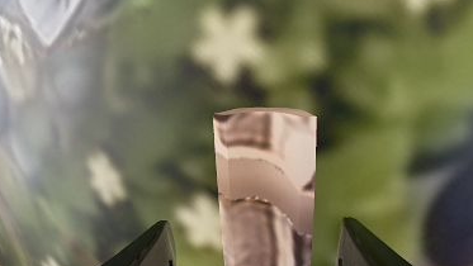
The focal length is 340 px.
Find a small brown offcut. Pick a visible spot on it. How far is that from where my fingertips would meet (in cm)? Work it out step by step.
Where the fingertips would meet: pixel (253, 239), depth ~ 9.5 cm
Small brown offcut: pixel (283, 142), depth ~ 9.9 cm
Ahead = object depth - fingertip depth = 9.9 - 9.5 = 0.4 cm
Right of the fingertips ~ 0.9 cm
Down from the fingertips ~ -2.9 cm
Total distance = sqrt(ahead**2 + right**2 + down**2) = sqrt(0.4**2 + 0.9**2 + (-2.9)**2) = 3.1 cm
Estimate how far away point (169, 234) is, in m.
0.09
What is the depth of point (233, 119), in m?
0.10
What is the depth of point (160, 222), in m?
0.09
